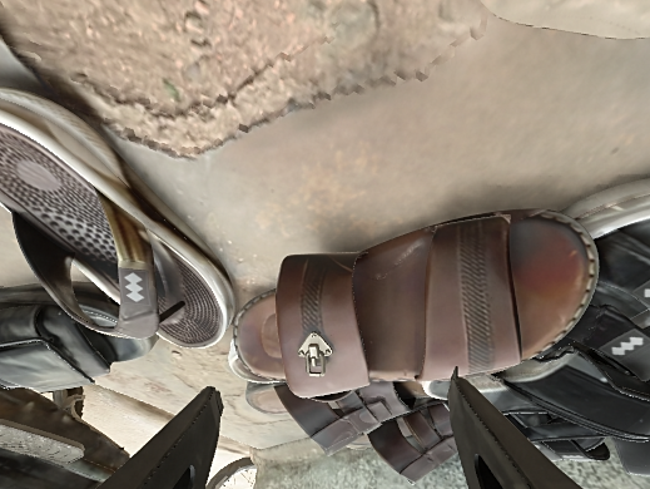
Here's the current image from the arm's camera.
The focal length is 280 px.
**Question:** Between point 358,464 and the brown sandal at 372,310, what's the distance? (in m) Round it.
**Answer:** Around 0.45 m.

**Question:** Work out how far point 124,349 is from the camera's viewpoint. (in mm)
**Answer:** Around 349 mm.

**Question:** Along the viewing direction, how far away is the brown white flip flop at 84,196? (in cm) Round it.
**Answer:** Around 21 cm.

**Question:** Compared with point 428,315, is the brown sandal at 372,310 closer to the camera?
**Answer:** No.

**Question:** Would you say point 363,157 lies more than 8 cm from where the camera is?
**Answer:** Yes.

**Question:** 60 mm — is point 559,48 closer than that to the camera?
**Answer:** No.

